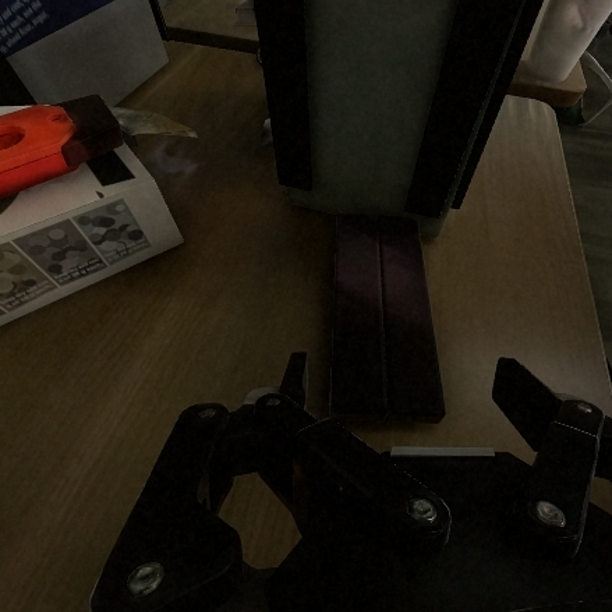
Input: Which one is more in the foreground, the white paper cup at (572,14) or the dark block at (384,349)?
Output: Should be the dark block.
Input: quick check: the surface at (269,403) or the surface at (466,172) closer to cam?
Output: The surface at (269,403), it seems.
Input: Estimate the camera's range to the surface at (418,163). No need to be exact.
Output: Somewhere near 0.22 m.
